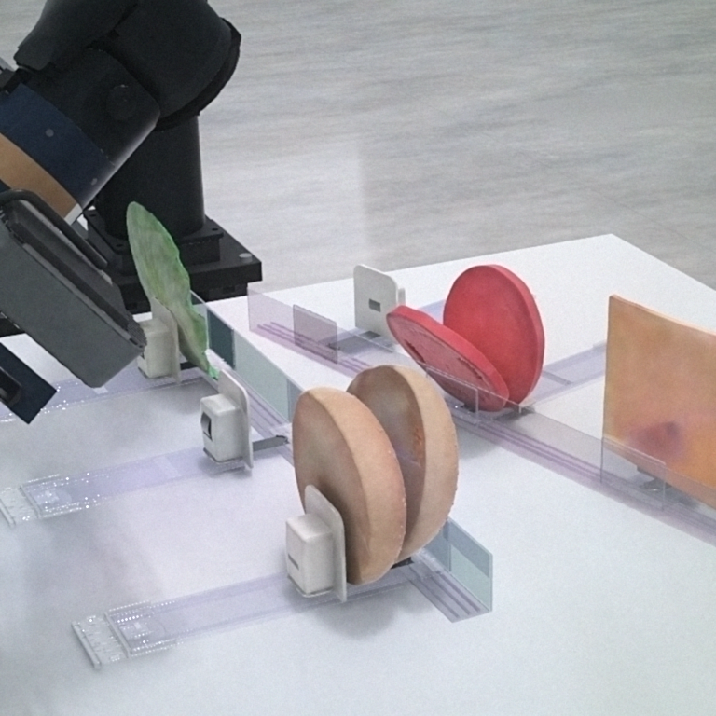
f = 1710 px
Looking at the spot at pixel (566,327) and the red tomato slice near (411,323), what sits nearer the lens is the red tomato slice near (411,323).
The clear rack near (311,339) lies at roughly 1.06 m from the camera.
Between the spot at pixel (477,679) and the spot at pixel (246,420), the one that lies farther from the camera is the spot at pixel (246,420).
Of the green lettuce near (161,268) and the spot at pixel (378,624), the one with the larger depth is the green lettuce near (161,268).
Between the spot at pixel (684,283) and the spot at pixel (669,433), the lens is nearest to the spot at pixel (669,433).
